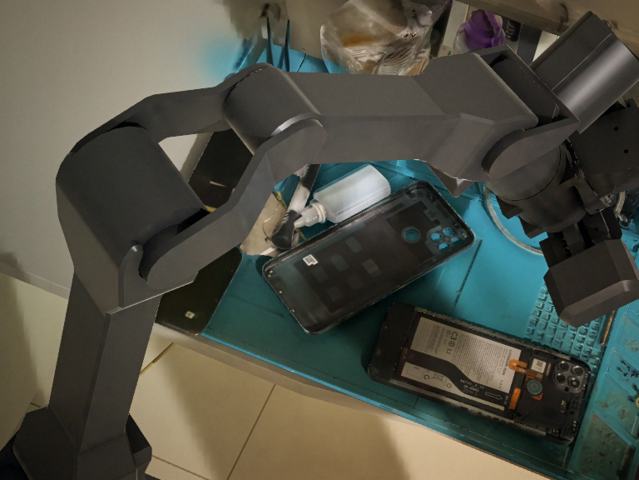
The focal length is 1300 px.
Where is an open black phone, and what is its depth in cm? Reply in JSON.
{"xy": [533, 379], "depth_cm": 101.5}
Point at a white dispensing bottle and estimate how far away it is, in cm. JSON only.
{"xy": [342, 200], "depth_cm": 108.2}
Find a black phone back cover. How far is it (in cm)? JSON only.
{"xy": [343, 257], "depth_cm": 107.5}
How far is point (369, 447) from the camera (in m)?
1.796
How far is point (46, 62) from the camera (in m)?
1.175
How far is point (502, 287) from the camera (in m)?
1.068
